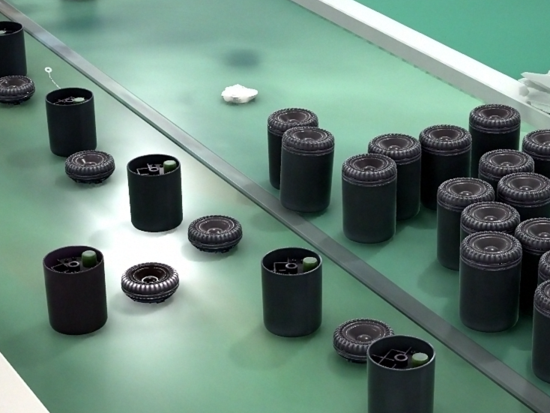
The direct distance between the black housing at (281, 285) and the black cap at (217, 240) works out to 20 centimetres.
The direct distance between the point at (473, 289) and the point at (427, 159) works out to 29 centimetres.
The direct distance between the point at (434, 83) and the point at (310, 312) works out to 72 centimetres.
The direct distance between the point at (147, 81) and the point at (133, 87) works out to 3 centimetres.
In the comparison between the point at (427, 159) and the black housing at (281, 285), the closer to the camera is the black housing at (281, 285).
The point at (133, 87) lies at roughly 224 centimetres from the camera.
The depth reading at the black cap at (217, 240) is 176 centimetres.
